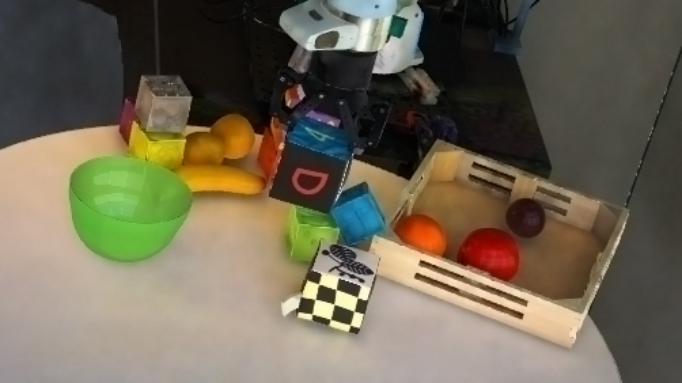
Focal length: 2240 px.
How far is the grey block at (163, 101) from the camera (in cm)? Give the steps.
Actual span ≈ 7.5 cm
Edge pixels: (161, 131), (165, 76)
Span in the image = √((165 - 161)² + (131 - 76)²) = 55 px
Depth = focal length × actual span / span in the image = 2240 × 7.5 / 55 = 305.5 cm
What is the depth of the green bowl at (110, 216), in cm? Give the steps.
Actual span ≈ 15.1 cm
Edge pixels: (70, 209), (189, 209)
Span in the image = 189 - 70 = 119 px
Depth = focal length × actual span / span in the image = 2240 × 15.1 / 119 = 284.2 cm
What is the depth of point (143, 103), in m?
2.96
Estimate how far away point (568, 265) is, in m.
2.98
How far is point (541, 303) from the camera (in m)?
2.80
